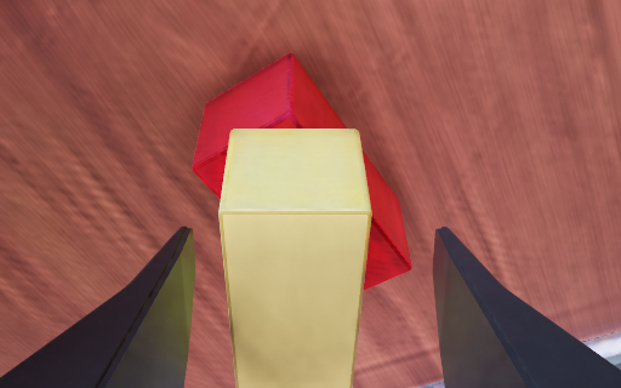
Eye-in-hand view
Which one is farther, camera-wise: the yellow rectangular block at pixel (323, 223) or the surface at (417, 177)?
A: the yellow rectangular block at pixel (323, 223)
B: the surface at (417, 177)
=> B
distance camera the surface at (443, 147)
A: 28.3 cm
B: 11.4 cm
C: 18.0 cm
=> C
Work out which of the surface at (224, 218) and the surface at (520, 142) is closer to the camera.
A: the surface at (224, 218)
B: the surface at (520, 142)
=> A
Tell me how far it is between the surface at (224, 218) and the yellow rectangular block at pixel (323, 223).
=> 1.9 cm.
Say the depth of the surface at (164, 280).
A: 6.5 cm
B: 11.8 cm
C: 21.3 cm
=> B
